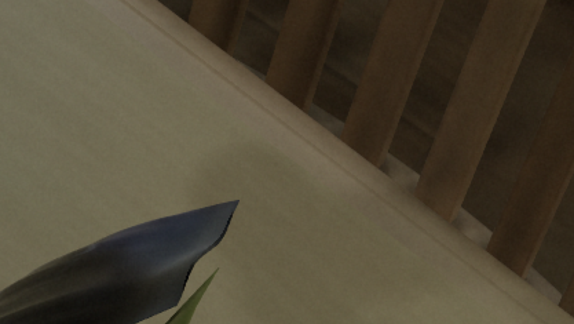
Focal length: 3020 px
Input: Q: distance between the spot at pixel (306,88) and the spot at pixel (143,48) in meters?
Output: 0.23
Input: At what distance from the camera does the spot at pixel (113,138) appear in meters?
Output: 1.20
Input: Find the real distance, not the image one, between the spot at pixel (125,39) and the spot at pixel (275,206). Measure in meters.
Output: 0.10
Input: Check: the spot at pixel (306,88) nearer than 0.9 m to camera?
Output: no
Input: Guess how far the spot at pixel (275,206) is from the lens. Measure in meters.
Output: 1.19
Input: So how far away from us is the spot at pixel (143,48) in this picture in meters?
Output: 1.22
